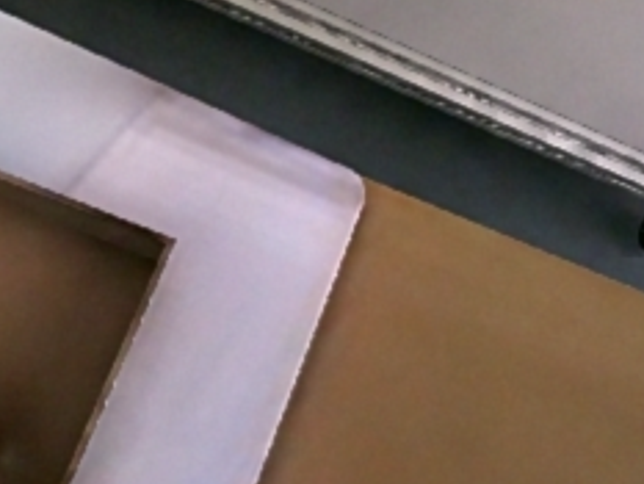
[request] Let me know the depth of the surface at x=239, y=435.
[reply] Approx. 0.426m.
[request] Now find how far the surface at x=239, y=435 is from the surface at x=299, y=64.
[reply] Approx. 0.916m.
[request] What is the distance between the camera and the surface at x=299, y=64?
[reply] Approx. 1.288m.
